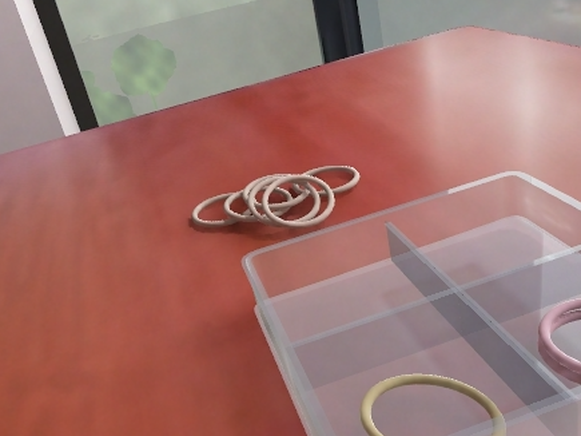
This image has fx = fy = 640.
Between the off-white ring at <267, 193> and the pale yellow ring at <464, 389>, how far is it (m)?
It comes to 0.089 metres.

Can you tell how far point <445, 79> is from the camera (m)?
Depth: 0.268 metres.

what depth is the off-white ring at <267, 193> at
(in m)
Approximately 0.177 metres.

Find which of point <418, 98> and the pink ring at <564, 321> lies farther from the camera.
The more distant is point <418, 98>.

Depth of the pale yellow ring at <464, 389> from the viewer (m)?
About 0.102 metres.

